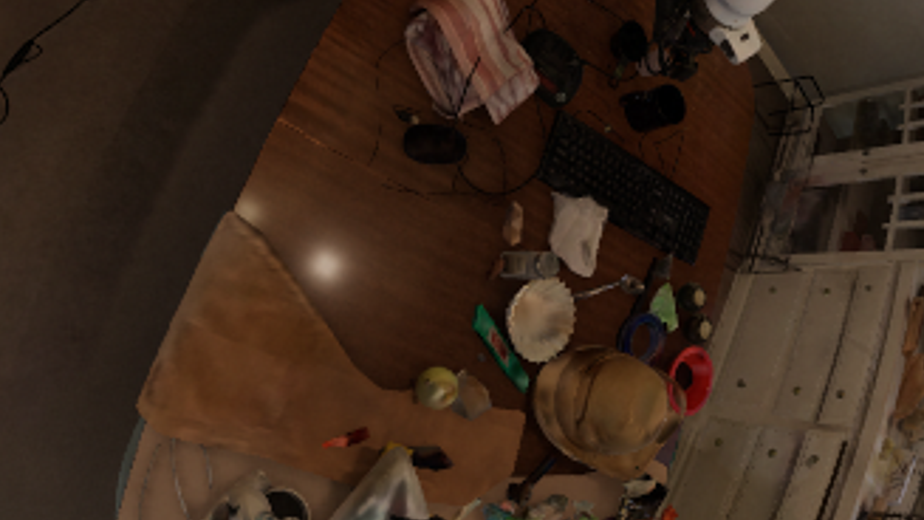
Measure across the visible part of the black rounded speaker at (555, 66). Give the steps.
True size: about 14.0 cm
Opposite edges: (543, 28), (567, 103)
Size in the image = sqrt((567 - 543)^2 + (103 - 28)^2) = 79 px
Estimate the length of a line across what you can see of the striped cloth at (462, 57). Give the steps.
True size: about 16.5 cm
Opposite edges: (421, 76), (513, 35)
Size in the image = sqrt((513 - 421)^2 + (76 - 35)^2) = 101 px
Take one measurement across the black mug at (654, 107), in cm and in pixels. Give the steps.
True size: about 12.4 cm
Opposite edges: (624, 115), (683, 101)
Size in the image = sqrt((683 - 624)^2 + (115 - 101)^2) = 61 px
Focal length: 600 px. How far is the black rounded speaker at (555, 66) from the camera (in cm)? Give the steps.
Distance from the camera = focal length * true size / size in the image = 600 * 14.0 / 79 = 106.3 cm
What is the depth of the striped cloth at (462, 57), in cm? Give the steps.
Distance from the camera = focal length * true size / size in the image = 600 * 16.5 / 101 = 98.0 cm
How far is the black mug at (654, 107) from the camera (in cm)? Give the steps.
Distance from the camera = focal length * true size / size in the image = 600 * 12.4 / 61 = 122.0 cm
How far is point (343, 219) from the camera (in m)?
0.842
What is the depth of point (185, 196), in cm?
138.6
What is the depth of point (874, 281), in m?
2.067
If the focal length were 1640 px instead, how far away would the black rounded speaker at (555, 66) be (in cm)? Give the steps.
Distance from the camera = focal length * true size / size in the image = 1640 * 14.0 / 79 = 290.6 cm
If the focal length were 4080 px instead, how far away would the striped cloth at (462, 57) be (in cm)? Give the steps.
Distance from the camera = focal length * true size / size in the image = 4080 * 16.5 / 101 = 666.5 cm
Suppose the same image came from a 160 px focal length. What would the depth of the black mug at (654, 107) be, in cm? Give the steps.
Distance from the camera = focal length * true size / size in the image = 160 * 12.4 / 61 = 32.5 cm
